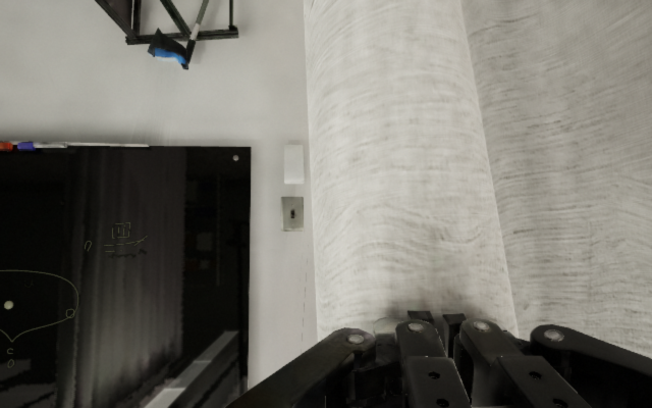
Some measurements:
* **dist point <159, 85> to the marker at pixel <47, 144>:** 0.37 metres
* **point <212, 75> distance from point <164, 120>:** 0.22 metres
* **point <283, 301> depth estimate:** 1.27 metres
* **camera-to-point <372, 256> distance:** 0.15 metres
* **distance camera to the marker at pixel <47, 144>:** 1.20 metres
